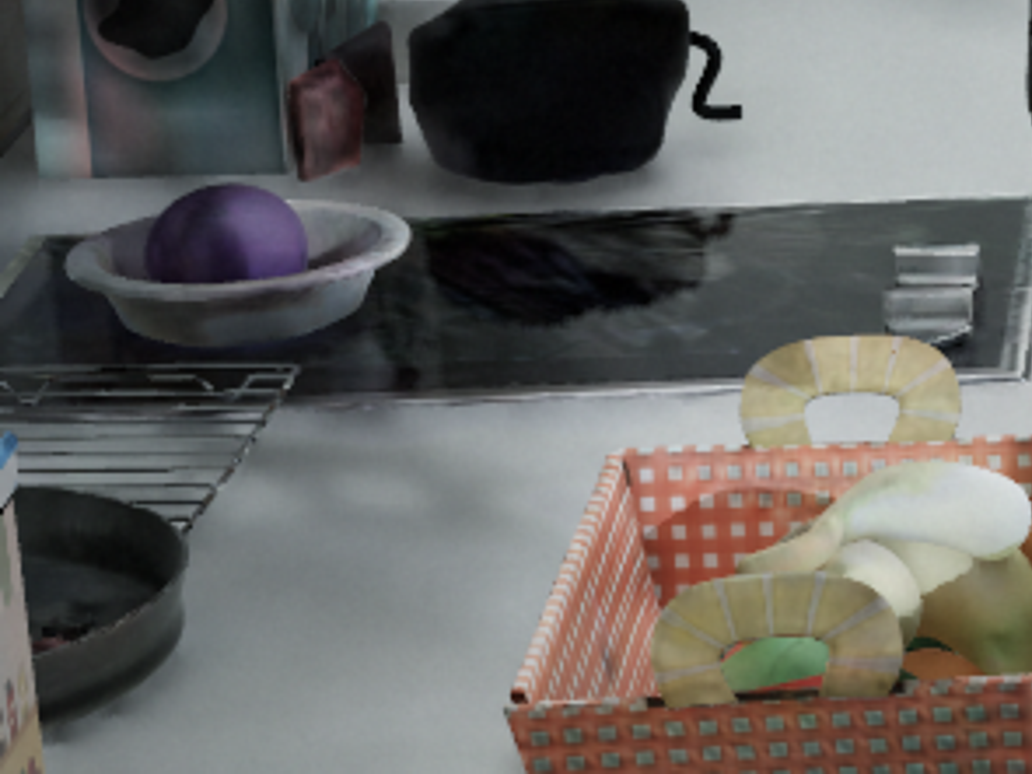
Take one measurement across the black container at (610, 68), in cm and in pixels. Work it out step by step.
Real size ≈ 16.0 cm
Edges: (409, 99), (720, 68)
Size in the image = √((720 - 409)² + (99 - 68)²) = 313 px
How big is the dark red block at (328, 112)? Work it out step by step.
Real size ≈ 5.7 cm
Edges: (323, 63), (335, 174)
Size in the image = √((335 - 323)² + (174 - 63)²) = 112 px
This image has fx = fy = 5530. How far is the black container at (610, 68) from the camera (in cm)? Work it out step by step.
Depth = focal length · real size / size in the image = 5530 · 16.0 / 313 = 282.7 cm
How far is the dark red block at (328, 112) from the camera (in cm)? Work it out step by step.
Depth = focal length · real size / size in the image = 5530 · 5.7 / 112 = 281.4 cm
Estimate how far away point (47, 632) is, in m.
2.142
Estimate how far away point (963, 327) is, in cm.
246.3
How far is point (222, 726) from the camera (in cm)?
206.0
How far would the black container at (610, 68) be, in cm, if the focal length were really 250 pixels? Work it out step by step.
Depth = focal length · real size / size in the image = 250 · 16.0 / 313 = 12.8 cm
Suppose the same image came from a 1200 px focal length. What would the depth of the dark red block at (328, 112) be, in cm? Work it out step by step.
Depth = focal length · real size / size in the image = 1200 · 5.7 / 112 = 61.1 cm
